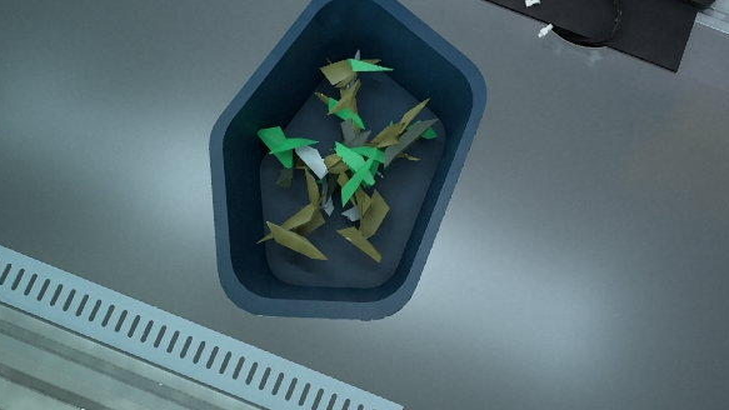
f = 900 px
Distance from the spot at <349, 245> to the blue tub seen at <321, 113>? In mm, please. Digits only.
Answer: 112
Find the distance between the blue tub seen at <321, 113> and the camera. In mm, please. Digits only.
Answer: 738
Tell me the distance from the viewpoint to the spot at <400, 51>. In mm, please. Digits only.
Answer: 697
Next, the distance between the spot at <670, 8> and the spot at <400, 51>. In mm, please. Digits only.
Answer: 243
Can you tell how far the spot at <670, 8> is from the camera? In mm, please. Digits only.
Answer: 745
